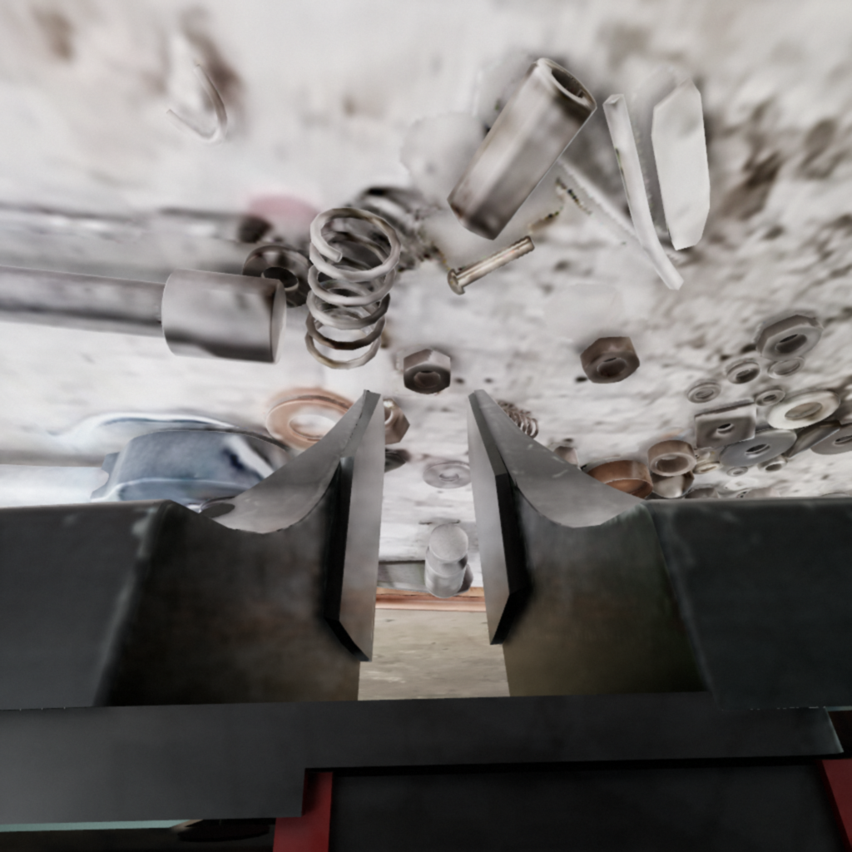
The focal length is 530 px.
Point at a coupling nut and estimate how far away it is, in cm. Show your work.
Pixel: (503, 154)
Edge pixels: (490, 129), (547, 172)
Size in the image = √((547 - 490)² + (172 - 129)²) = 71 px
Actual size ≈ 1.2 cm
Distance from the camera = focal length · actual size / size in the image = 530 · 1.2 / 71 = 9.0 cm
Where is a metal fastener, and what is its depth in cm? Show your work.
Pixel: (514, 250)
Edge pixels: (449, 285), (534, 246)
Size in the image = √((534 - 449)² + (285 - 246)²) = 94 px
Actual size ≈ 2.0 cm
Distance from the camera = focal length · actual size / size in the image = 530 · 2.0 / 94 = 11.3 cm
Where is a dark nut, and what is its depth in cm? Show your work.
Pixel: (420, 384)
Edge pixels: (403, 371), (450, 371)
Size in the image = 450 - 403 = 47 px
Actual size ≈ 1.3 cm
Distance from the camera = focal length · actual size / size in the image = 530 · 1.3 / 47 = 14.7 cm
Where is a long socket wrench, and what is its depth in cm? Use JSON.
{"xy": [239, 335], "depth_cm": 11.1}
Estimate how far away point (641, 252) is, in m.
0.12
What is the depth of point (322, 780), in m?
0.03
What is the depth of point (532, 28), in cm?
8.5
